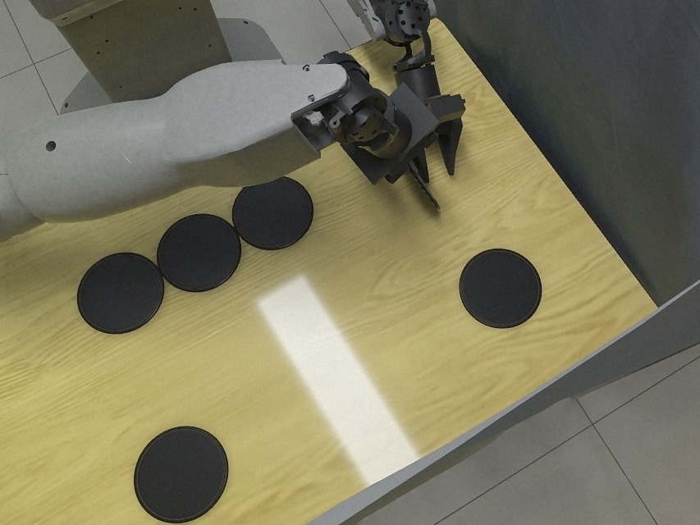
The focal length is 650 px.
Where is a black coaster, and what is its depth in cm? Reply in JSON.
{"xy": [112, 296], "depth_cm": 87.4}
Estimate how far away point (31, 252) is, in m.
0.89
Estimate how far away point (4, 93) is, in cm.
179.8
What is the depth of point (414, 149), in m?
0.74
